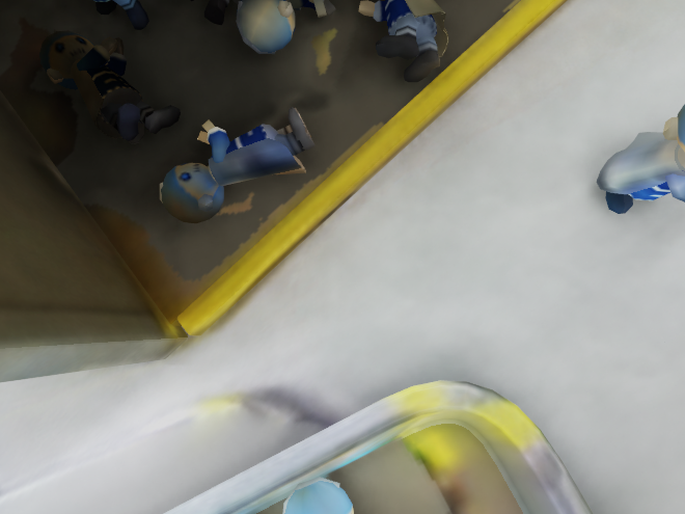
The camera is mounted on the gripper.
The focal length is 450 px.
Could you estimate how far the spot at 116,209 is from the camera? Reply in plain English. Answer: From where the picture was taken, the spot at 116,209 is about 19.8 centimeters away.
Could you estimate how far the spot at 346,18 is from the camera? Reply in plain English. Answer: From where the picture was taken, the spot at 346,18 is about 19.2 centimeters away.
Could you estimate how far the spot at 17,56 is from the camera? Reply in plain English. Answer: From where the picture was taken, the spot at 17,56 is about 21.8 centimeters away.
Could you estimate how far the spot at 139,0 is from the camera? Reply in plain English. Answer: From where the picture was taken, the spot at 139,0 is about 21.1 centimeters away.
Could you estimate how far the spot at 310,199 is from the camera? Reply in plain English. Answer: From where the picture was taken, the spot at 310,199 is about 18.1 centimeters away.
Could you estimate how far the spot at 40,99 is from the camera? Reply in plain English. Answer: From where the picture was taken, the spot at 40,99 is about 21.3 centimeters away.
